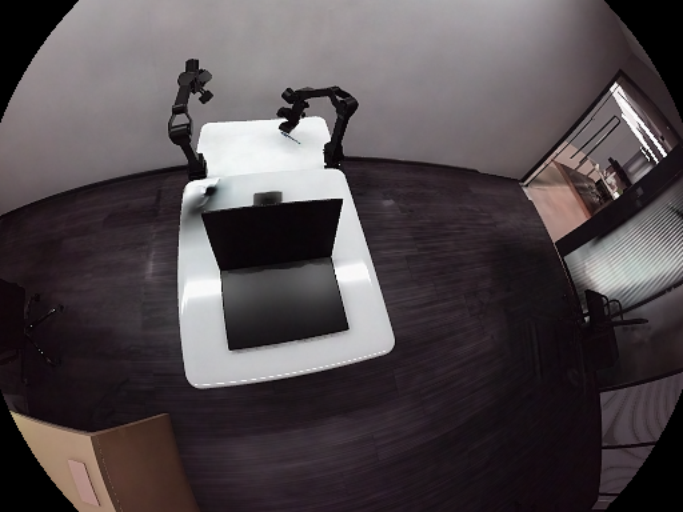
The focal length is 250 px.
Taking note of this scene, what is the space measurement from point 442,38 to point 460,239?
1.649 metres

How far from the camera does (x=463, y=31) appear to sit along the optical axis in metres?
1.073

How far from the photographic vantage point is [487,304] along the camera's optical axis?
184.2cm

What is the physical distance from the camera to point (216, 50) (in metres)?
0.992

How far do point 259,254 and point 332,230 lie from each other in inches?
9.30

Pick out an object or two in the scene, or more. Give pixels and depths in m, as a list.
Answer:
- laptop [292, 263]: 0.820 m

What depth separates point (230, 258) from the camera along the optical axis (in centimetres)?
71.7

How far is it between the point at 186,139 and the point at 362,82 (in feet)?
4.257

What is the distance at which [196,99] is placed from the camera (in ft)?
4.097

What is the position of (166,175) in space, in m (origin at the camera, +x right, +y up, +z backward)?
(-1.478, 0.680, -1.696)

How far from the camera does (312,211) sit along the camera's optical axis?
0.674m

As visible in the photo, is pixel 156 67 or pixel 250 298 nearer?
pixel 250 298

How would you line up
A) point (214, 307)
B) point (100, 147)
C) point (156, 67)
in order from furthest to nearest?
point (100, 147), point (156, 67), point (214, 307)

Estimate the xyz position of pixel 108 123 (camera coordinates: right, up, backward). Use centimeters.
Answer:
(-166.5, 94.9, -107.1)

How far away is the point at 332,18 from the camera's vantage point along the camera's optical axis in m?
0.982

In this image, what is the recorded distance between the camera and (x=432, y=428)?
1.327 meters

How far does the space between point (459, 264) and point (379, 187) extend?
3.105 feet

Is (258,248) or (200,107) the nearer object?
(258,248)
